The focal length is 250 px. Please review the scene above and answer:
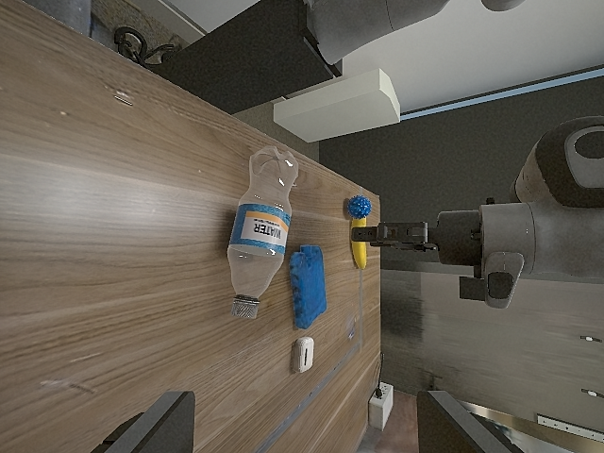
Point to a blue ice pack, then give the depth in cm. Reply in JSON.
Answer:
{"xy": [312, 300], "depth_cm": 45.9}

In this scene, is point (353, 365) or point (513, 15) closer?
point (353, 365)

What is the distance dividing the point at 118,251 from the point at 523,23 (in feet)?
6.526

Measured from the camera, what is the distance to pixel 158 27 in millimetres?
1134

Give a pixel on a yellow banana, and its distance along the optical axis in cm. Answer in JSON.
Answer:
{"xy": [359, 253], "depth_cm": 67.9}

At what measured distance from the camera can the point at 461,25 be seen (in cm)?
131.7

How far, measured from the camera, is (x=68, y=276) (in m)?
0.191

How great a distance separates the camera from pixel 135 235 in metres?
0.231

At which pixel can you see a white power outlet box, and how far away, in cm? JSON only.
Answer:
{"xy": [377, 415], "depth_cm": 76.2}

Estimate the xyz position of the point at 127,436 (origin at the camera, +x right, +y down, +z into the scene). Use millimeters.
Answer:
(-36, 44, 53)

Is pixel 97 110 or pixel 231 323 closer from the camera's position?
pixel 97 110

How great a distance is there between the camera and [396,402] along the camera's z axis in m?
0.972

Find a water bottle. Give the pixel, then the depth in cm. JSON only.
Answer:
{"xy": [270, 186], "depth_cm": 31.3}

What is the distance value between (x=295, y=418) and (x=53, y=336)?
405 mm

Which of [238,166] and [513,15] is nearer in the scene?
[238,166]

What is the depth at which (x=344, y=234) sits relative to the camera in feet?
2.149

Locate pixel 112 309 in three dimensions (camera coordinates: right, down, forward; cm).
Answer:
(-16.0, 7.0, 21.5)

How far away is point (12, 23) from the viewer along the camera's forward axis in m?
0.169

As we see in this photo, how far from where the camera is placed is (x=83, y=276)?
0.652 feet

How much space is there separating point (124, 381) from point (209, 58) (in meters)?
0.717

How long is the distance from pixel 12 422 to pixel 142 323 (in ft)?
0.293

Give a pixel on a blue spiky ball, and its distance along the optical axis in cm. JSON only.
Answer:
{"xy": [360, 203], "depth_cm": 63.1}
